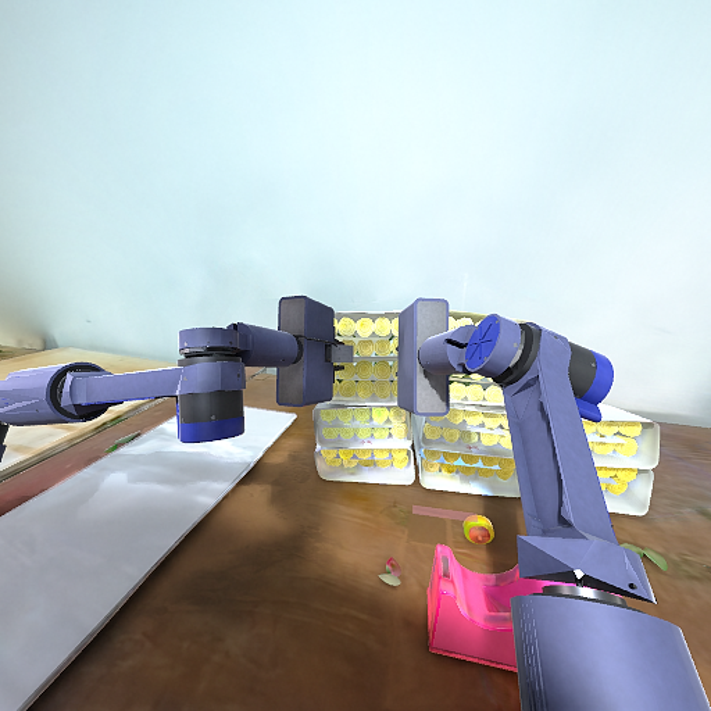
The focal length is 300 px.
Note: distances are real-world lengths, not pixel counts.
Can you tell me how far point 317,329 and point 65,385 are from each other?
27.3cm

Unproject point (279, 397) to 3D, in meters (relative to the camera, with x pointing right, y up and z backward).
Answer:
(-0.103, -0.058, -0.412)

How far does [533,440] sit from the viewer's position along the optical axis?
0.205 m

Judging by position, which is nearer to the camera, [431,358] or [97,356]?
[431,358]

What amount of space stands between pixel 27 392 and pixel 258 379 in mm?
834

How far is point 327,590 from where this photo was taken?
16.21 inches

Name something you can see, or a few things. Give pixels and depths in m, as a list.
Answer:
- yellow tape roll (478, 529): 0.465 m

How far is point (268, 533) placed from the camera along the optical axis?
19.55 inches

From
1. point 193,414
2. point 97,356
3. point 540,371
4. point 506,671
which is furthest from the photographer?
point 97,356

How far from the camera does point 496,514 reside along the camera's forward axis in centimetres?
54.0

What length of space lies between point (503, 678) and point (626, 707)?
32.7 centimetres

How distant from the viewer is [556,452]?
0.579 ft

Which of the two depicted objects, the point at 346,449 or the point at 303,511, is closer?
the point at 303,511

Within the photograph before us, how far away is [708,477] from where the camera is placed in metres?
0.643

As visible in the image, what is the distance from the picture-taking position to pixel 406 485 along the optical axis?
608 mm

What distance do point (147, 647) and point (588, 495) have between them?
487 mm

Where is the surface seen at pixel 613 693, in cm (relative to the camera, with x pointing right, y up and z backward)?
(9.0, -11.8, -10.6)

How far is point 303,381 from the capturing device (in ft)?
1.312
